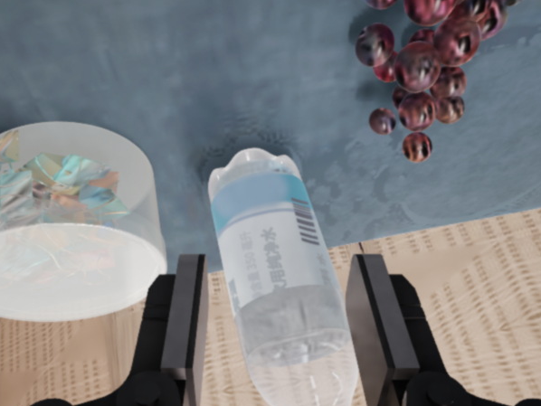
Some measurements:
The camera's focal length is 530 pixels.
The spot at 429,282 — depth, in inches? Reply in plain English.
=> 40.3 inches from the camera.
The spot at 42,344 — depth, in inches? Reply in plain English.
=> 42.3 inches from the camera.
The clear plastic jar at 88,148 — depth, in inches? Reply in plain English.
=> 9.7 inches from the camera.
